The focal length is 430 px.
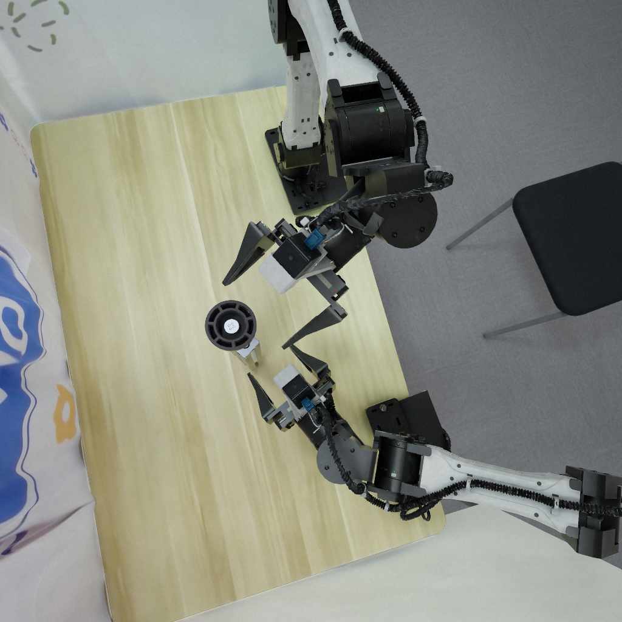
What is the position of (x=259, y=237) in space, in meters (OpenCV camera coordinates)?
(-0.054, -0.077, 0.455)

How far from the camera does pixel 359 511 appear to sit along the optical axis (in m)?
0.831

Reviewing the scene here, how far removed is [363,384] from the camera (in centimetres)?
87.8

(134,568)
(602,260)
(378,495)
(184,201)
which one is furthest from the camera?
(602,260)

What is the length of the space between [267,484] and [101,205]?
2.137 ft

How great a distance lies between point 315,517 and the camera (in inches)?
32.33

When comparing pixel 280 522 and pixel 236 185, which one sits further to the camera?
pixel 236 185

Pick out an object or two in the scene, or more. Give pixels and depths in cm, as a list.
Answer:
- chair (578, 265): 128.2 cm

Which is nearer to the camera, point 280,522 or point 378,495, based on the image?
point 378,495

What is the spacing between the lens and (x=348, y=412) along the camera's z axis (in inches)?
34.04

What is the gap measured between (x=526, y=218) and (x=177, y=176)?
39.35 inches

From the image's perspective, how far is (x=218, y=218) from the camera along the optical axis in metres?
0.914

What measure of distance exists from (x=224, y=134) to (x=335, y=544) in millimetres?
869

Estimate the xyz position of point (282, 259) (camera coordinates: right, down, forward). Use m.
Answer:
(-0.025, -0.045, 0.379)

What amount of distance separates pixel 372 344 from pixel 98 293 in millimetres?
558

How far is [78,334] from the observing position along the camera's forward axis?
2.763ft

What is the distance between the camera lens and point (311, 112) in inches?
27.78

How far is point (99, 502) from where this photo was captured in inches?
31.11
